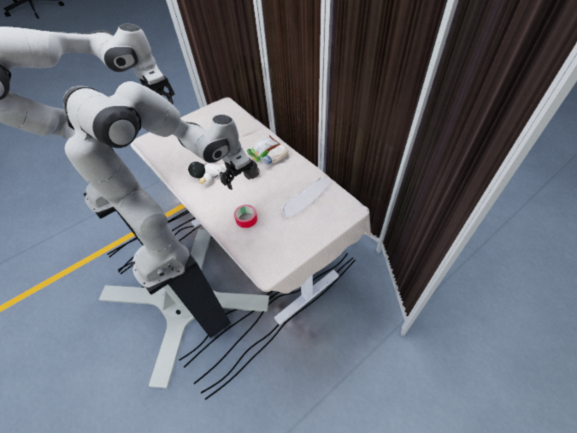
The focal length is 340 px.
Prompt: Need depth of the surface at (334, 370) from the camera.
1: 6.0 feet 2: 11.1 feet 3: 20.6 feet
Response: 1

Prompt: Give the depth of the surface at (78, 391) relative to the camera.
1: 3.5 feet 2: 2.0 feet 3: 10.7 feet 4: 6.1 feet
Response: 4

Prompt: Does the white flat panel near (310, 194) fall at a range of less than 3.5 feet from the camera?
1: Yes 2: No
Response: 2

Prompt: What distance separates the surface at (317, 276) from the camera?
1: 3.9 feet 2: 23.8 feet 3: 7.1 feet 4: 13.0 feet
Response: 3

Prompt: Say the depth of the surface at (388, 67).
1: 9.7 feet 2: 2.2 feet 3: 4.7 feet
Response: 3

Prompt: Estimate the camera's range to the surface at (102, 128).
1: 2.9 feet 2: 5.0 feet 3: 1.7 feet
Response: 1

Prompt: How far away from the viewer does the surface at (232, 101) sit?
1: 2.6 feet 2: 1.6 feet 3: 7.1 feet 4: 4.3 feet
Response: 3

